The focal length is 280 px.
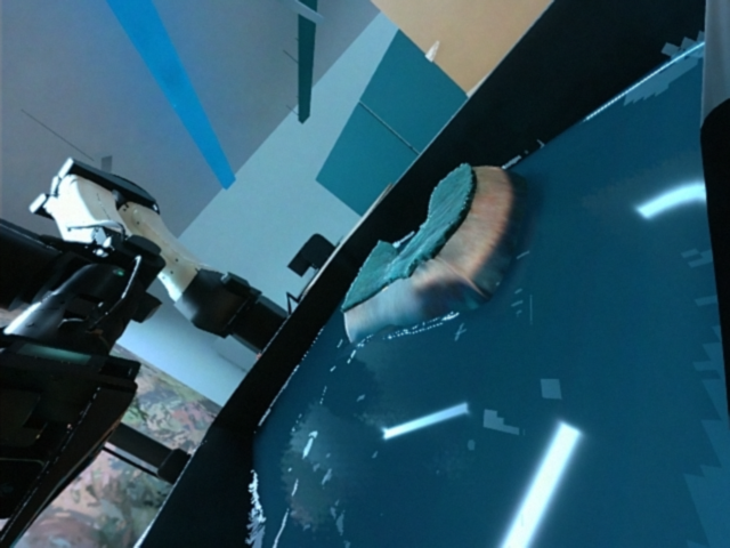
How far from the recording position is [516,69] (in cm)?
9.5

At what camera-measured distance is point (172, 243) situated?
43.7 cm

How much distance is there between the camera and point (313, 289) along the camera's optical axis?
270mm

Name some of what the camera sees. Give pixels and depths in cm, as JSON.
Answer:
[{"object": "sponge", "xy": [481, 243], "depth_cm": 7.8}]

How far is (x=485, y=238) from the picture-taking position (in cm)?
7.9

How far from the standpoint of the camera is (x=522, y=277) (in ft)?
0.216

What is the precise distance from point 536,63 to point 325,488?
147mm

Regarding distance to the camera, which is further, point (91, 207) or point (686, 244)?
point (91, 207)

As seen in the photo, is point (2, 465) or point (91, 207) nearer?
point (2, 465)

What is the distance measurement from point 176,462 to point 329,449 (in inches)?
18.52

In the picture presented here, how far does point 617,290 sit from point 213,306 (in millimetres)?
426

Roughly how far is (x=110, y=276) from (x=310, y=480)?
0.878 ft

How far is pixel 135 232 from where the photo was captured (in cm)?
43.2

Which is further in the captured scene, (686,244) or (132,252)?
(132,252)

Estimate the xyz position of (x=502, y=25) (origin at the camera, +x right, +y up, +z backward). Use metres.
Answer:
(0.200, 0.362, -0.403)

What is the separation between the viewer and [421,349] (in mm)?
84

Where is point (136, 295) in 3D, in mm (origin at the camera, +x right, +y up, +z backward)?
(-216, -20, -261)

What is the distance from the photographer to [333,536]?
64mm
